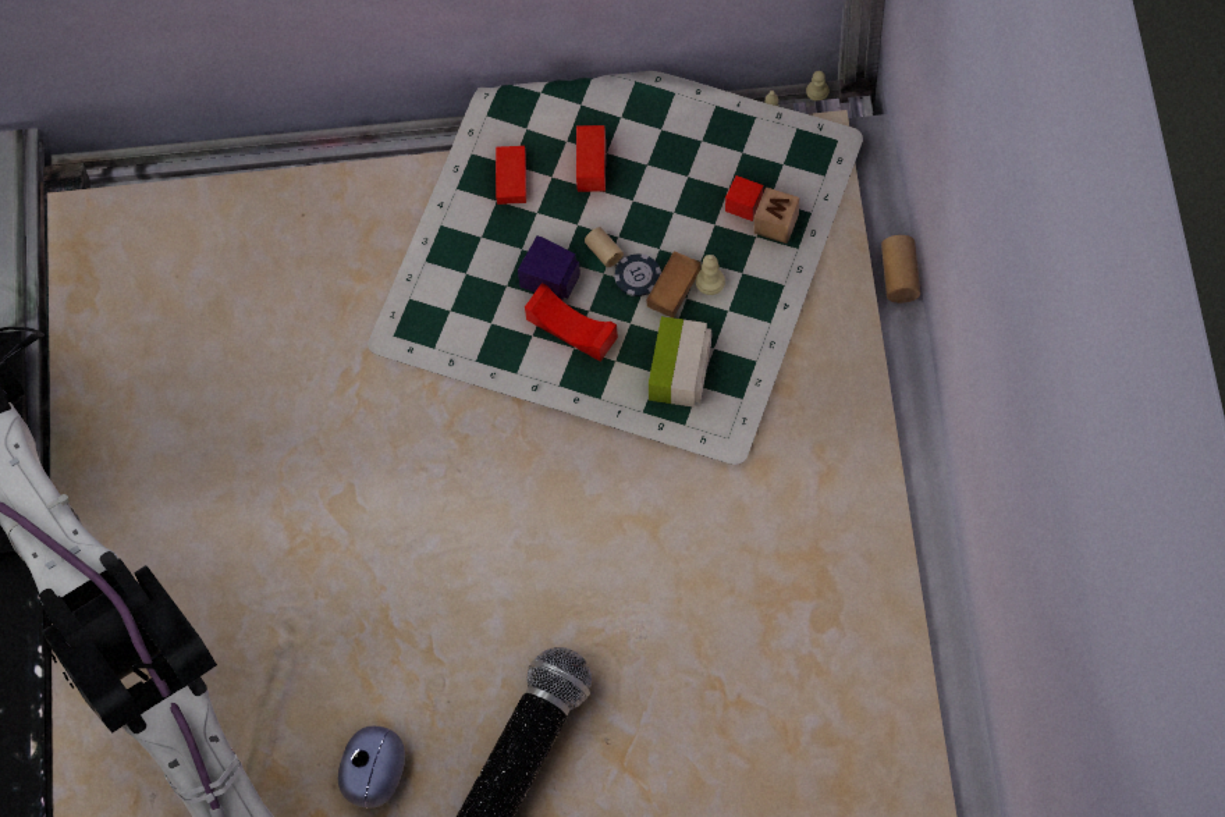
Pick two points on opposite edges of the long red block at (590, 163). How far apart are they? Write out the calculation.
Actual size ~ 5.8 cm
Opposite edges: (590, 125), (590, 192)
Apparent size = 192 - 125 = 67 px
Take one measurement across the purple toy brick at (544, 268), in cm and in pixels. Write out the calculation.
Actual size ~ 4.9 cm
Opposite edges: (523, 258), (574, 283)
Apparent size = sqrt((574 - 523)**2 + (283 - 258)**2) = 57 px
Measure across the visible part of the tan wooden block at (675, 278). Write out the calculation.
Actual size ~ 5.4 cm
Opposite edges: (658, 311), (688, 257)
Apparent size = sqrt((688 - 658)**2 + (311 - 257)**2) = 62 px
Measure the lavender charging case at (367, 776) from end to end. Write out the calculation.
Actual size ~ 6.4 cm
Opposite edges: (358, 805), (384, 728)
Apparent size = sqrt((384 - 358)**2 + (805 - 728)**2) = 81 px
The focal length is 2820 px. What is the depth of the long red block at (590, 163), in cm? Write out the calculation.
Distance from the camera = focal length * actual size / apparent size = 2820 * 5.8 / 67 = 244.1 cm
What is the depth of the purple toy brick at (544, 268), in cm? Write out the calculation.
Distance from the camera = focal length * actual size / apparent size = 2820 * 4.9 / 57 = 242.4 cm
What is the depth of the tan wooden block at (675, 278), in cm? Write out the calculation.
Distance from the camera = focal length * actual size / apparent size = 2820 * 5.4 / 62 = 245.6 cm
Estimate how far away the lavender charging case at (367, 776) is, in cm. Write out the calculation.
Distance from the camera = focal length * actual size / apparent size = 2820 * 6.4 / 81 = 222.8 cm
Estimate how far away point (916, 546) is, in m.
2.299
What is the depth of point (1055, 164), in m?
1.678
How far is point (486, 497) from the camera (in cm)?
232.2
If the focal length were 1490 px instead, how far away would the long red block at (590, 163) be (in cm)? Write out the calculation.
Distance from the camera = focal length * actual size / apparent size = 1490 * 5.8 / 67 = 129.0 cm
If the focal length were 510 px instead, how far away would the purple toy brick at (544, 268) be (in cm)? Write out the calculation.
Distance from the camera = focal length * actual size / apparent size = 510 * 4.9 / 57 = 43.8 cm
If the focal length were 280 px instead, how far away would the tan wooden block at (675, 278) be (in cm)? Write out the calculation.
Distance from the camera = focal length * actual size / apparent size = 280 * 5.4 / 62 = 24.4 cm
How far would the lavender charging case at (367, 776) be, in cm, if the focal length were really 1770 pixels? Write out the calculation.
Distance from the camera = focal length * actual size / apparent size = 1770 * 6.4 / 81 = 139.9 cm
